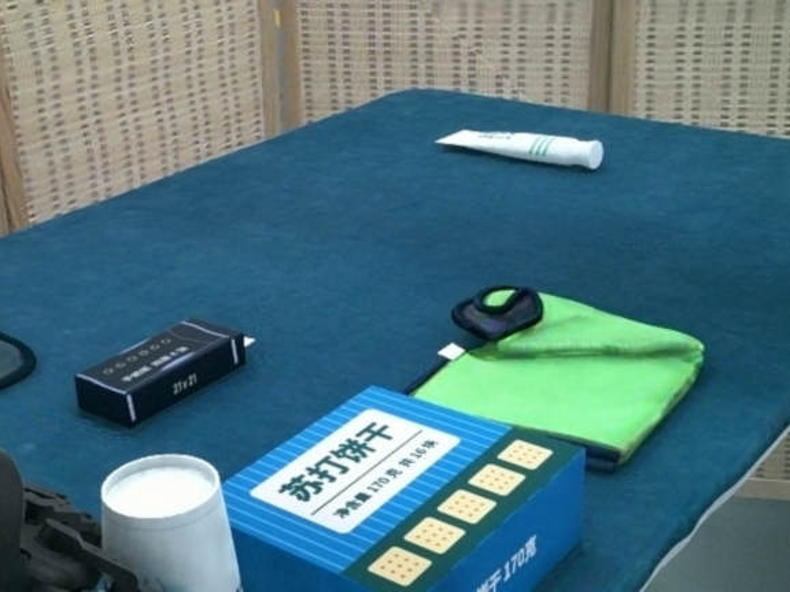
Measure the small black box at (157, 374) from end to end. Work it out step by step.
Real span ≈ 12.3 cm
Endpoints: (85, 411), (241, 333)
Span in the image = √((241 - 85)² + (411 - 333)²) = 174 px
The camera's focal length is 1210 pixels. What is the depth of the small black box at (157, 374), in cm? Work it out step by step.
Distance from the camera = focal length × real span / span in the image = 1210 × 12.3 / 174 = 85.5 cm
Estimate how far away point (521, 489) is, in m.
0.598
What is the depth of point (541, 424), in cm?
74.5
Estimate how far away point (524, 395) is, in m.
0.778
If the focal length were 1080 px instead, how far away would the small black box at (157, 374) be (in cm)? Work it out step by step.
Distance from the camera = focal length × real span / span in the image = 1080 × 12.3 / 174 = 76.3 cm
